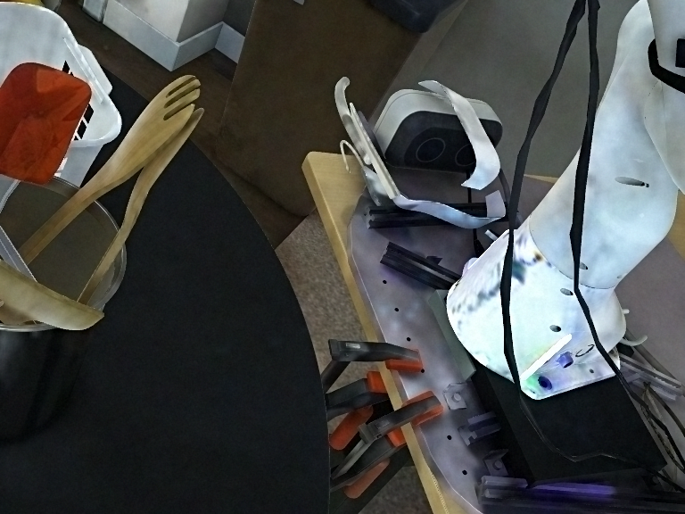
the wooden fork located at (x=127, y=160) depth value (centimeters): 52.4
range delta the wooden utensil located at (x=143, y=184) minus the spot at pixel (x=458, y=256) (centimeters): -50.5
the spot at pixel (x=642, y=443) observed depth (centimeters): 86.8
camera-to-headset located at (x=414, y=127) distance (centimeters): 101.2
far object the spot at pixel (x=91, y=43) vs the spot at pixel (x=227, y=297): spot at pixel (x=91, y=43)
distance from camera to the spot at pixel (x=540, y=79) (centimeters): 206.8
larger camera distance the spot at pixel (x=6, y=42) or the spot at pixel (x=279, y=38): spot at pixel (x=279, y=38)
